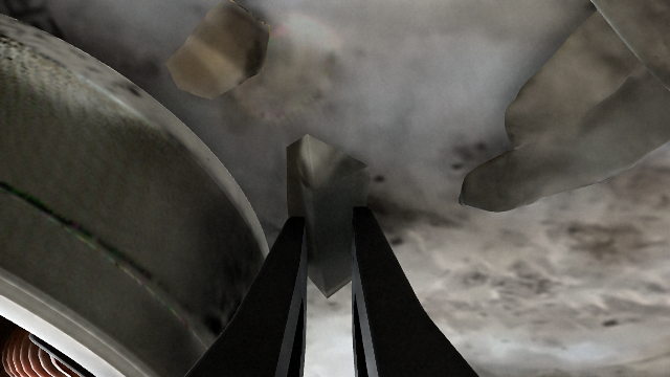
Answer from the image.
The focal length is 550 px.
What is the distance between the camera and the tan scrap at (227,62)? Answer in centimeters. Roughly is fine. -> 9cm
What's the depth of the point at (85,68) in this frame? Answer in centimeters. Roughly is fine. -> 8cm
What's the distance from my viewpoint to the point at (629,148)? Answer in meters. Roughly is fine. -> 0.07m
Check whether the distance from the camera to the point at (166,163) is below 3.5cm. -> no
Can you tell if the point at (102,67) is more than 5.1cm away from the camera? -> yes
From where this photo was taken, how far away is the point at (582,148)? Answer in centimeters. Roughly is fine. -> 8cm
